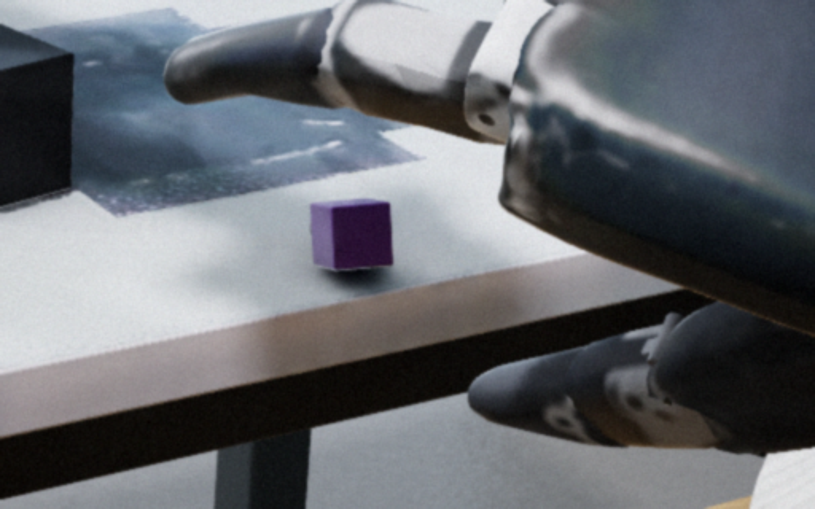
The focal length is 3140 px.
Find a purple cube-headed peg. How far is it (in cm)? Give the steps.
Location: (341, 239)
Edges: (349, 198), (352, 268)
Size in pixels = √((352 − 349)² + (268 − 198)²) = 70 px
Physical size ≈ 1.9 cm
Depth = focal length × physical size ÷ size in pixels = 3140 × 1.9 ÷ 70 = 85.2 cm
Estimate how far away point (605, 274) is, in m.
0.87
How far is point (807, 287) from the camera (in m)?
0.49
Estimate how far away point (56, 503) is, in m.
2.37
